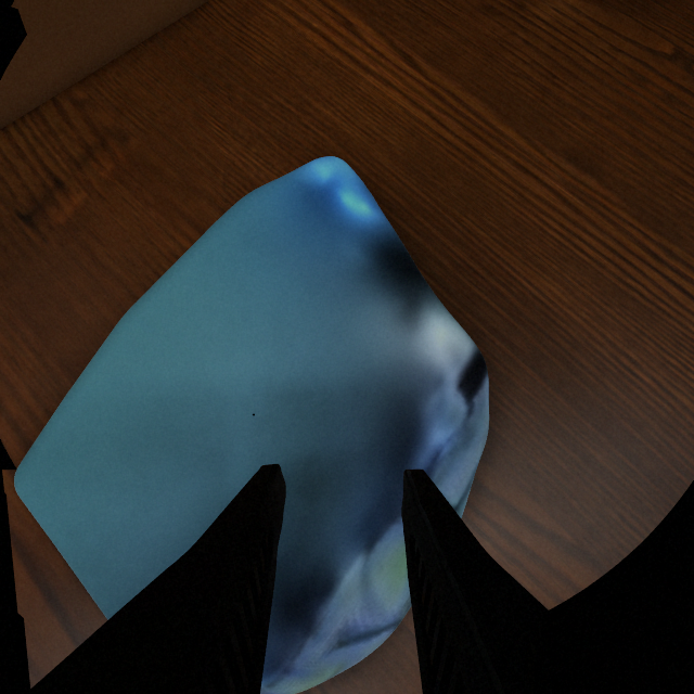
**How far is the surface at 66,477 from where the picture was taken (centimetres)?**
19.0 centimetres

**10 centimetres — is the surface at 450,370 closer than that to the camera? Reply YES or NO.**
NO

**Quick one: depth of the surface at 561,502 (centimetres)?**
20.1 centimetres

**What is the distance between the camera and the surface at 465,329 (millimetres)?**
224 millimetres

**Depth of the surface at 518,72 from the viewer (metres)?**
0.268 metres

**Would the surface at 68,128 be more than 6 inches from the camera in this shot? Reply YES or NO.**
YES

